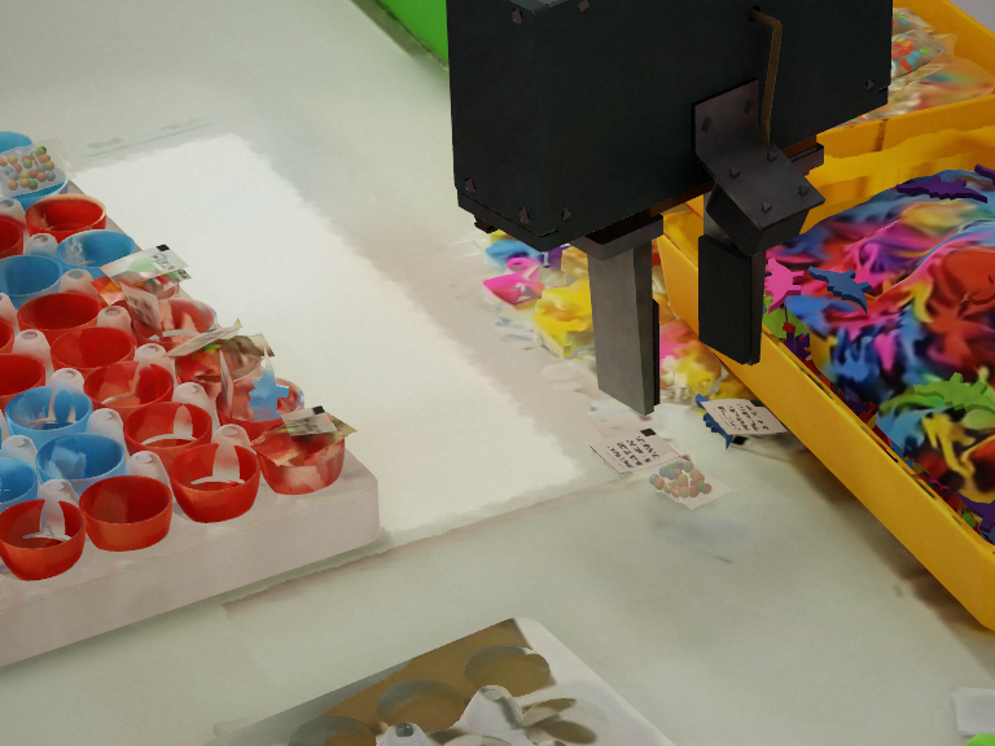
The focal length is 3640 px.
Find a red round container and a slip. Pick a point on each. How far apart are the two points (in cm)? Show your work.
Red round container: at (183, 315), depth ~ 130.1 cm
Slip: at (318, 416), depth ~ 121.2 cm
Difference in the image plane ~ 6.3 cm
Depth difference = 130.1 - 121.2 = 8.9 cm
Straight-line distance = sqrt(difference in the image plane**2 + depth difference**2) = sqrt(6.3**2 + 8.9**2) = 10.9 cm
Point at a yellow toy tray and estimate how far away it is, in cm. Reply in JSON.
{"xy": [933, 548], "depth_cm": 118.7}
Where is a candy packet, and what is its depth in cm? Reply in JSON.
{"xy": [682, 482], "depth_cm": 123.6}
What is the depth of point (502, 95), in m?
1.11
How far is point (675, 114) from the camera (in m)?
1.14
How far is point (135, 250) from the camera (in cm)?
133.1
